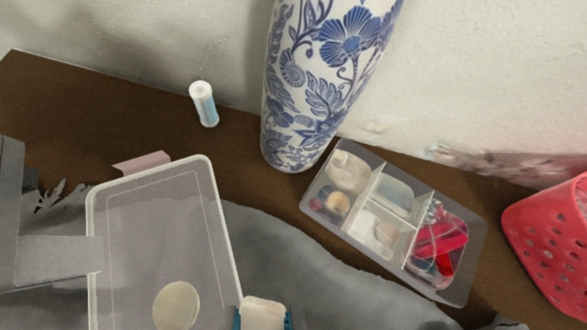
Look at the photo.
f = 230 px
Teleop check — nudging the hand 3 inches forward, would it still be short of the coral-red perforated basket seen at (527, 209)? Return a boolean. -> true
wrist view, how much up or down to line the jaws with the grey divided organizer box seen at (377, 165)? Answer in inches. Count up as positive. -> +2.6
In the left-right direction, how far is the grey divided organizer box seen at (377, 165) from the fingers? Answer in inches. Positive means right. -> +5.0
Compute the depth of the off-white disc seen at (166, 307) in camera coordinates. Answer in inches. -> 5.6
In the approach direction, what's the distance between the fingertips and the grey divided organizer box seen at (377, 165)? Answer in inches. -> 5.9
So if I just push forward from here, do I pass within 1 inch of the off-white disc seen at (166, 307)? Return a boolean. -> false
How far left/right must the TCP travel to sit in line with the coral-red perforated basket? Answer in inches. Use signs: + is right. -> +10.3
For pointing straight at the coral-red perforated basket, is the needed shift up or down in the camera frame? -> up
